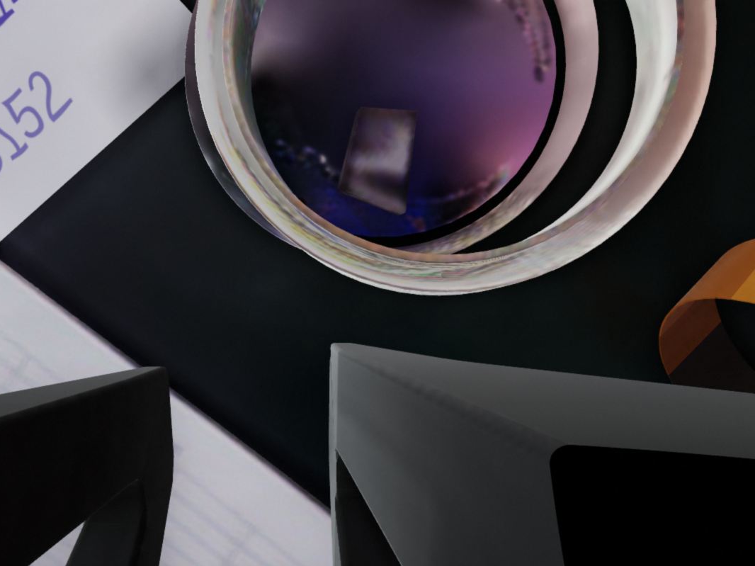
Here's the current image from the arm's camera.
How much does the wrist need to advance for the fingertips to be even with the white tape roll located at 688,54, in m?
0.056 meters or so.
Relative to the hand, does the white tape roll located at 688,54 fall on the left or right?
Confirmed: right.
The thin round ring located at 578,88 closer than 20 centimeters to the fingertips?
Yes.
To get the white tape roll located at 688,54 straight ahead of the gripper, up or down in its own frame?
Move up.
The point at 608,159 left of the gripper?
No.
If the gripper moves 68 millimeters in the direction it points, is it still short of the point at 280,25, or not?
Yes.
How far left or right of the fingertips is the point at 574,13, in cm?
Probably 6.2 centimeters right.
